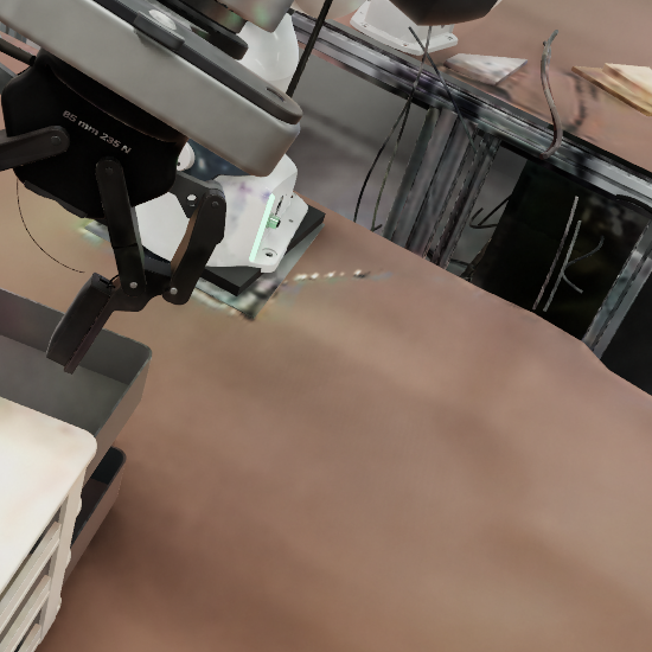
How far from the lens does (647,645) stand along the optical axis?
774mm

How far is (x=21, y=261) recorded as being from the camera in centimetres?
93.0

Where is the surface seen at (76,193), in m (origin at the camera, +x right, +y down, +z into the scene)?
(-0.115, -0.061, 0.454)

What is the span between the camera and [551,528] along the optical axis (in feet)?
2.785

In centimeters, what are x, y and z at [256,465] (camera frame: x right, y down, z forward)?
(-5.7, 11.5, 80.9)

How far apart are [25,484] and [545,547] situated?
0.470 meters

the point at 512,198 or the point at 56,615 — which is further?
the point at 512,198

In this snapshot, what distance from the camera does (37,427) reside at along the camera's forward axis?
0.566 metres

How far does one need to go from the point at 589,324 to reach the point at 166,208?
1175 mm

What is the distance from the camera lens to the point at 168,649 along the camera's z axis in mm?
655

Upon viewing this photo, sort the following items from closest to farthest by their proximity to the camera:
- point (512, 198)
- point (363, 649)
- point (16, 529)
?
point (16, 529) → point (363, 649) → point (512, 198)

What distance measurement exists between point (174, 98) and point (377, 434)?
1.827 feet

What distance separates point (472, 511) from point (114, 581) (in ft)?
1.026

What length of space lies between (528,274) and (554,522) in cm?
111.7

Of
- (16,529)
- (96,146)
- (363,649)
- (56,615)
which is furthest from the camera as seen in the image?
(363,649)

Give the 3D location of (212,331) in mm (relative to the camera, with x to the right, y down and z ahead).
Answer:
(-107, 5, 929)

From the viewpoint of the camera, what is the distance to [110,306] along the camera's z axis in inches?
18.88

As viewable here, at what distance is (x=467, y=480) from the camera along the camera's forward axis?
86.6 cm

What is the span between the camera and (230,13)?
0.420 metres

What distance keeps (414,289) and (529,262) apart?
2.880 feet

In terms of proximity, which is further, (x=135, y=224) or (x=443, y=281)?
(x=443, y=281)

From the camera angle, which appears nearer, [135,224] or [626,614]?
[135,224]

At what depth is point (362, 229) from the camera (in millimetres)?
1157
